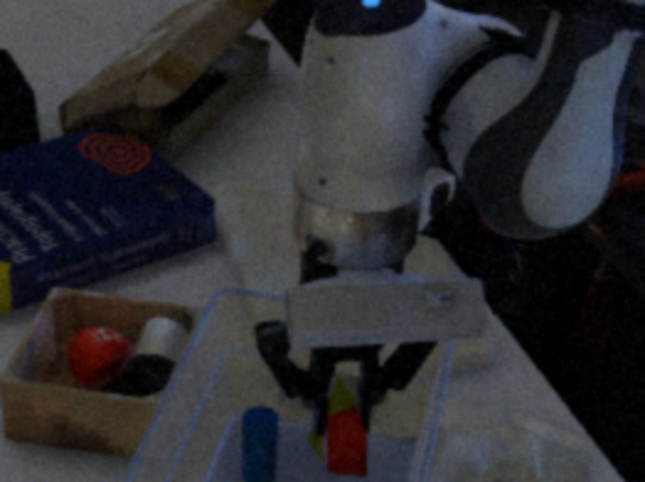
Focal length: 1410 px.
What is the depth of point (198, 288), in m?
1.32
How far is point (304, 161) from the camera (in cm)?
93.5
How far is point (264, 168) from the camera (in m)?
1.51
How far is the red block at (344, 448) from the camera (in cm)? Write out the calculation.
Physical size ≈ 4.9 cm
Edge pixels: (344, 411), (344, 474)
Size in pixels = 474 - 411 = 63 px
Distance from the camera = focal length × physical size / size in pixels = 1410 × 4.9 / 63 = 109.7 cm
